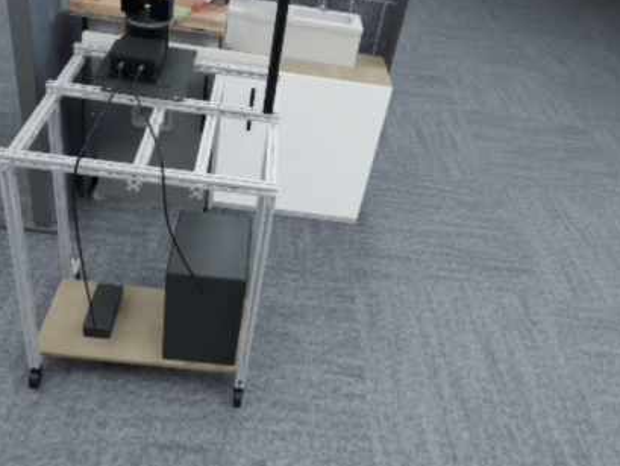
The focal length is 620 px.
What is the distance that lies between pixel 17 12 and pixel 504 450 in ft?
4.802

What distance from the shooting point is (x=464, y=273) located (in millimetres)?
1894

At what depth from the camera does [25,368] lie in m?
1.367

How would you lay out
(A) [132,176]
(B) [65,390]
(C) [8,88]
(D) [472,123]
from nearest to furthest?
(A) [132,176] < (B) [65,390] < (C) [8,88] < (D) [472,123]

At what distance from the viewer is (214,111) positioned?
1.223 meters

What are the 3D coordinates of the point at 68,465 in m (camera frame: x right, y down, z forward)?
(-0.477, 0.458, 1.218)

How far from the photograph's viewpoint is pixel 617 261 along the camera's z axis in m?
2.082

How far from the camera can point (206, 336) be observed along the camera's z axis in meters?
1.298

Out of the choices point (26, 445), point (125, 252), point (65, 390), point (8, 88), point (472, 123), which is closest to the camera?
point (26, 445)

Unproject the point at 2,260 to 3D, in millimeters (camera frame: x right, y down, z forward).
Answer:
(-815, 72, 1603)

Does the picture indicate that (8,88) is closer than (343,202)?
No

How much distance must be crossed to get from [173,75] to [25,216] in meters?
0.768

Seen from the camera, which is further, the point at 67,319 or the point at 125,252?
the point at 125,252

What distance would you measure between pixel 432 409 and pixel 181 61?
99.0cm

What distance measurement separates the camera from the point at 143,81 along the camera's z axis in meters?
1.227

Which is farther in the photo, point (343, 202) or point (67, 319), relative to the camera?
point (343, 202)

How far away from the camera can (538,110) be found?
2944 millimetres

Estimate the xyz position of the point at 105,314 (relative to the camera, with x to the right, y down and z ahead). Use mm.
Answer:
(-457, 182, 1365)

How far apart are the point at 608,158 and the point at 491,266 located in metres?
1.094

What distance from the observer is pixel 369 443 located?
54.27 inches

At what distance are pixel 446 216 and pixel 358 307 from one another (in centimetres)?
59.3

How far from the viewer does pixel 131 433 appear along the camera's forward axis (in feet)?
4.245

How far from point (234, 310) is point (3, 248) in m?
0.786
